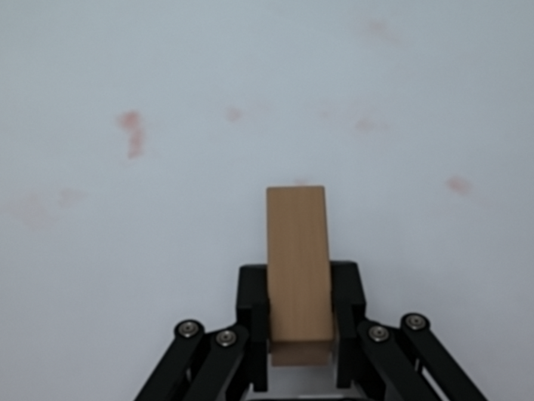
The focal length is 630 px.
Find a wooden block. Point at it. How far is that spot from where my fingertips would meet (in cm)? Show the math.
Where the fingertips would meet: pixel (297, 277), depth: about 18.2 cm
Wooden block: pixel (290, 291), depth: about 16.5 cm
Forward = object depth - fingertip depth = 16.5 - 18.2 = -1.7 cm
Right of the fingertips: about -0.2 cm
Down from the fingertips: about 0.1 cm
Straight-line distance = sqrt(forward^2 + right^2 + down^2) = sqrt((-1.7)^2 + (-0.2)^2 + 0.1^2) = 1.7 cm
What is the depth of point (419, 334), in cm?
15.0
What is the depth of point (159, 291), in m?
0.219
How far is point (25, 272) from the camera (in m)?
0.223
